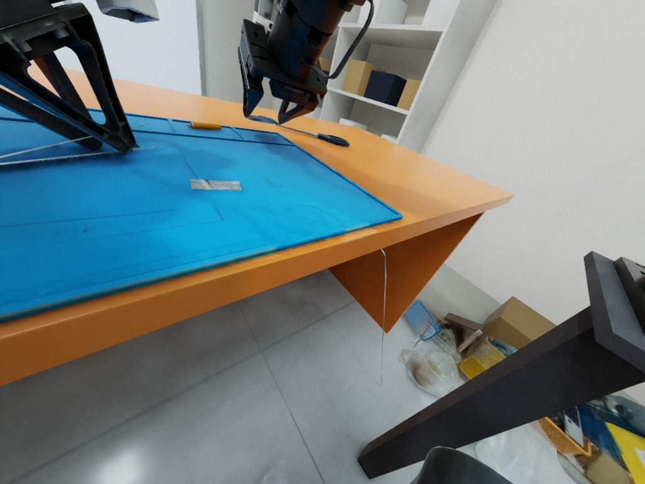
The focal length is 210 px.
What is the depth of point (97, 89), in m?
0.14
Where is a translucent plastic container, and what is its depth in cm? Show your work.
Position in the image: (438, 373)
Opposite edges: (427, 378), (445, 359)
Apparent size = √((445 − 427)² + (378 − 359)²) = 26 px
Actual size ≈ 10.1 cm
Distance from the camera = focal length × actual size ÷ apparent size = 210 × 10.1 ÷ 26 = 81.6 cm
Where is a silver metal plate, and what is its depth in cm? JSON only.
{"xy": [198, 183], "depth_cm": 17.4}
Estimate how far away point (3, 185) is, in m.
0.12
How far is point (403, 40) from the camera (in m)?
1.33
